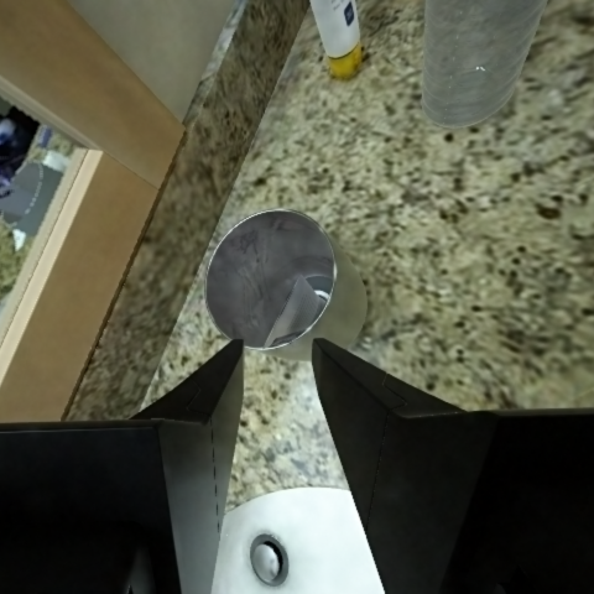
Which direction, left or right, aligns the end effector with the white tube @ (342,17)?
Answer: right
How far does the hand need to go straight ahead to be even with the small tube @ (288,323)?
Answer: The small tube @ (288,323): 1.0 in.
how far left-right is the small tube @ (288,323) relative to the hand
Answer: Roughly 0.3 in right for the small tube @ (288,323).
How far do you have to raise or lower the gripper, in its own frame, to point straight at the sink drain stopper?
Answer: Estimate: 14.8 in down.
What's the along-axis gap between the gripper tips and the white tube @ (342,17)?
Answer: I'd say 8.1 in.
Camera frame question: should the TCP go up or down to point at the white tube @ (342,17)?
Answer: Up from the camera's view.
